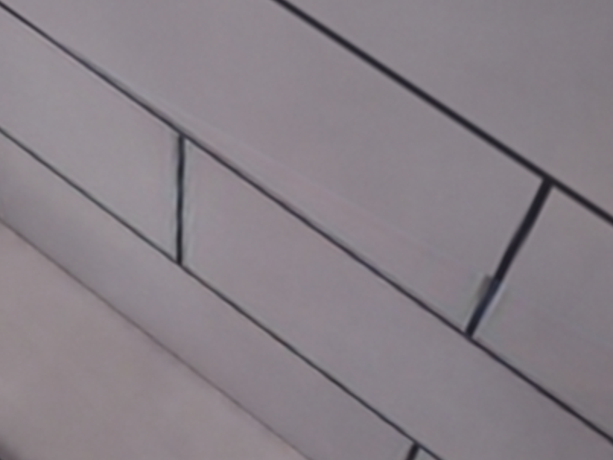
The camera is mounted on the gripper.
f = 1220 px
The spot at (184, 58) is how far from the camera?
~16 cm.
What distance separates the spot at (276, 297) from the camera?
~19 cm.
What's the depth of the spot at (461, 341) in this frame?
~16 cm.
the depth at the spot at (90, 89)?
~18 cm.
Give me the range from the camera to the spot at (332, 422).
~21 cm.
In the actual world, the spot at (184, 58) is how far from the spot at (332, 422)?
~8 cm.
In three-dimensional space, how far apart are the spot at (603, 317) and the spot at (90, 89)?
~8 cm.
